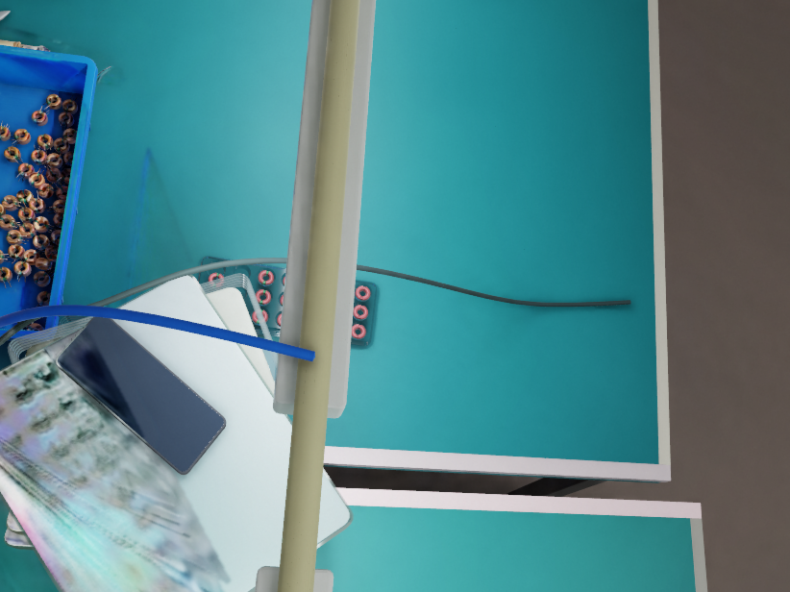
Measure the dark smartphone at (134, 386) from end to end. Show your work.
Physical size ≈ 20.2 cm
Endpoints: (76, 335), (207, 450)
Apparent size = √((207 - 76)² + (450 - 335)²) = 174 px
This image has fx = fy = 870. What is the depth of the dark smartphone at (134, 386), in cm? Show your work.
Distance = focal length · physical size / apparent size = 870 · 20.2 / 174 = 101.0 cm
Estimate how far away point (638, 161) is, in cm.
152.6
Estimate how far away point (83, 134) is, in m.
1.247
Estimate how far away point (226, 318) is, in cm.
109.4
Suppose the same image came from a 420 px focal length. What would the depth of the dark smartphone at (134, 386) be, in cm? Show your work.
Distance = focal length · physical size / apparent size = 420 · 20.2 / 174 = 48.8 cm
